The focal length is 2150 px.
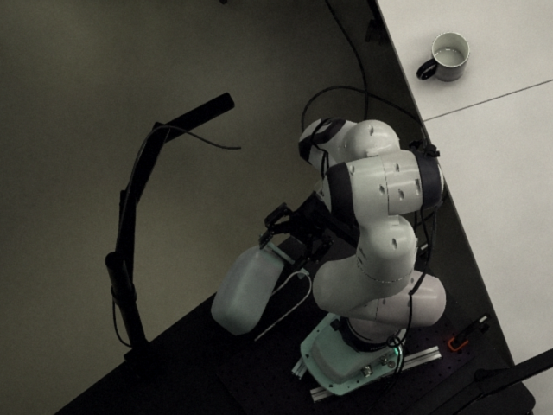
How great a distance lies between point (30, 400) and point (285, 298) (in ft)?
3.223

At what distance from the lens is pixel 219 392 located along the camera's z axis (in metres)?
4.487

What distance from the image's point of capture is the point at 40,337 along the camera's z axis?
5.296m

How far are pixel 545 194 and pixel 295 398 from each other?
706mm

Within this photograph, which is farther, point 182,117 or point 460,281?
point 460,281

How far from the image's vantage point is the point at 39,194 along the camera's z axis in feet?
17.708

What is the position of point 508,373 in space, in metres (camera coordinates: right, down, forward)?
(0.418, 0.298, 3.876)

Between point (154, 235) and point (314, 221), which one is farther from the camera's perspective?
point (154, 235)

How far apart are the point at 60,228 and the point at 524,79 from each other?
1.315 meters

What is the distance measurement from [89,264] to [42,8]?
692 millimetres

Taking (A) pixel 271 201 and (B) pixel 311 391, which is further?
(A) pixel 271 201

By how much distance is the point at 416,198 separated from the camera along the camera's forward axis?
3856 mm

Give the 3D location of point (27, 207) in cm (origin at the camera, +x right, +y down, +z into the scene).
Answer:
(-62.3, 0.1, 538.8)

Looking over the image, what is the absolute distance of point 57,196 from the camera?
5396 millimetres

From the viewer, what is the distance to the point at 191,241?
17.595ft

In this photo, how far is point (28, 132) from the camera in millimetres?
5443

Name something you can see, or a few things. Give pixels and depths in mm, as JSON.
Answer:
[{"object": "black cup", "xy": [446, 56], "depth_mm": 4707}, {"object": "pale rounded casing", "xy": [252, 286], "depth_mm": 4441}]

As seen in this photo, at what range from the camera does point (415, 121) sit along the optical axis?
5.449 m
